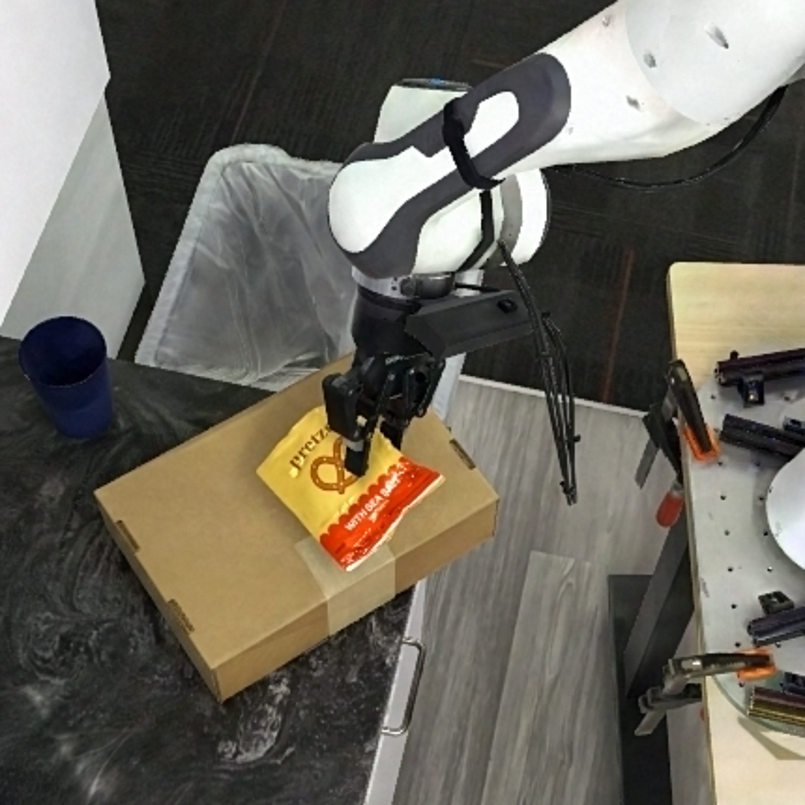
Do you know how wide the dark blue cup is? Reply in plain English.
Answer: In reality, the dark blue cup is 0.08 m wide.
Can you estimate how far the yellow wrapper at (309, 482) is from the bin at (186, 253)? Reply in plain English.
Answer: Going straight from the bin at (186, 253) to the yellow wrapper at (309, 482) covers 0.59 m.
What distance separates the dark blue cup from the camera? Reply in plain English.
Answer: The estimated depth of the dark blue cup from the camera is 1.51 m.
